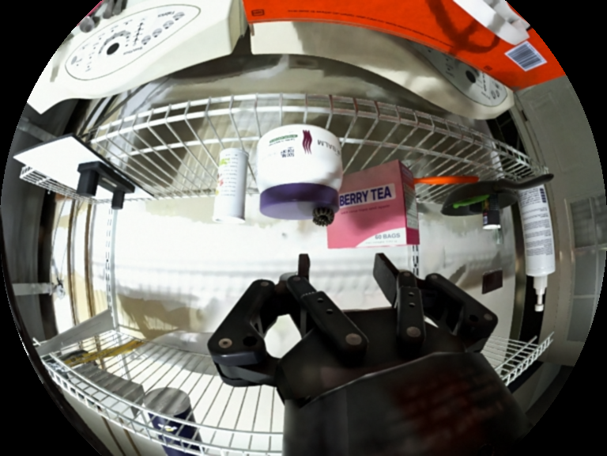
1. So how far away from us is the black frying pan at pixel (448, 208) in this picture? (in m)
0.440 metres
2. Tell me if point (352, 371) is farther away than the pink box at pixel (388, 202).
no
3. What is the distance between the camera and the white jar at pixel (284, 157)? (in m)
0.193 metres
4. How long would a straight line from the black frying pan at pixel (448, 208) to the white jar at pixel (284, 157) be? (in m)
0.457 metres
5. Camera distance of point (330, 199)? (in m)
0.204 metres
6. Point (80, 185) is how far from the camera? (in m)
0.185 metres
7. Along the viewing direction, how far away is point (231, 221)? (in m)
0.266 metres
